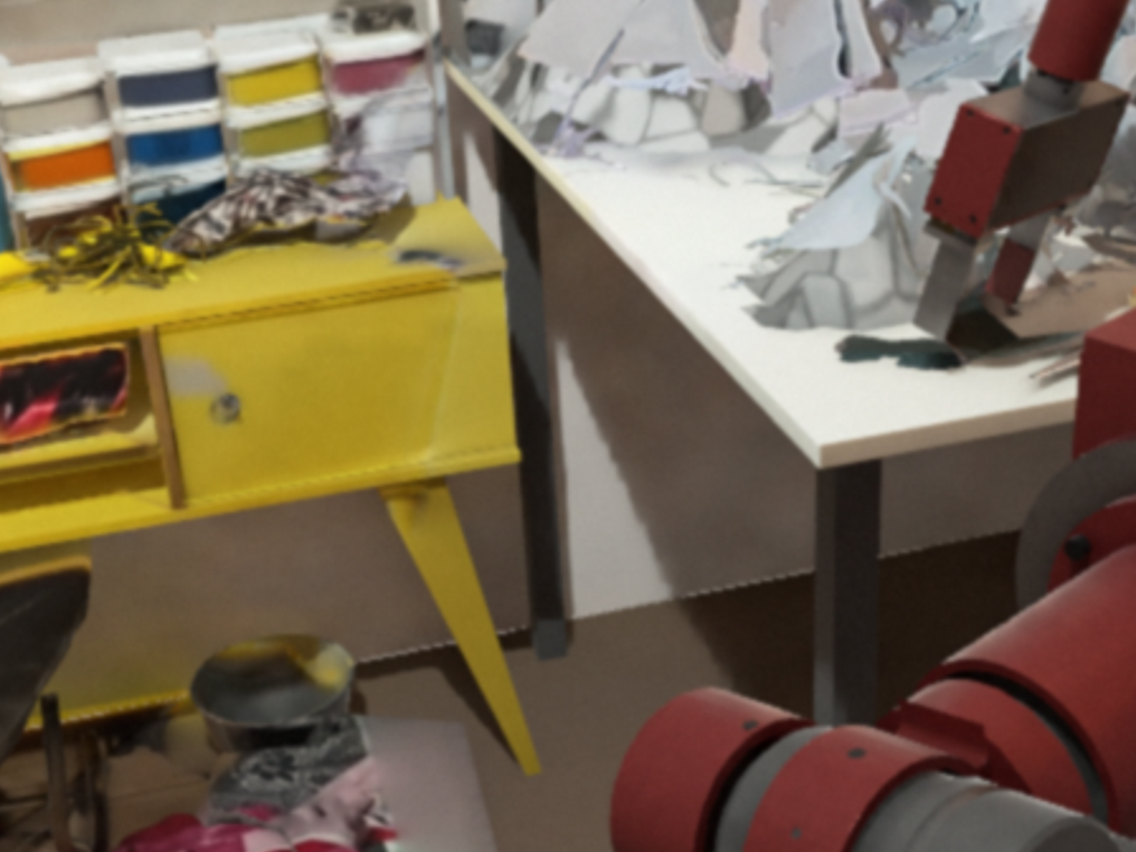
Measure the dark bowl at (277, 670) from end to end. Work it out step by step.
Real size ≈ 20.0 cm
Opposite edges: (193, 700), (349, 682)
Apparent size = √((349 − 193)² + (700 − 682)²) = 157 px
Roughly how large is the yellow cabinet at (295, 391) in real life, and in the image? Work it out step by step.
Real size ≈ 37.2 cm
Opposite edges: (172, 412), (509, 356)
Apparent size = √((509 − 172)² + (412 − 356)²) = 342 px
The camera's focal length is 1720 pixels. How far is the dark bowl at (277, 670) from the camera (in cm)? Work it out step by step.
Depth = focal length × real size / apparent size = 1720 × 20.0 / 157 = 219.1 cm
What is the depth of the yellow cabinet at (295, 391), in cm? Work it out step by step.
Depth = focal length × real size / apparent size = 1720 × 37.2 / 342 = 187.1 cm
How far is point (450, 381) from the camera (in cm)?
190.3
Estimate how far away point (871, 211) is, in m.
1.21
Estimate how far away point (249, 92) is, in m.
1.93
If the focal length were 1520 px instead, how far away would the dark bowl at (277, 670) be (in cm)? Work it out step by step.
Depth = focal length × real size / apparent size = 1520 × 20.0 / 157 = 193.6 cm
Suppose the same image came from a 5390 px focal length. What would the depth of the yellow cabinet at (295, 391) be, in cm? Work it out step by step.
Depth = focal length × real size / apparent size = 5390 × 37.2 / 342 = 586.3 cm
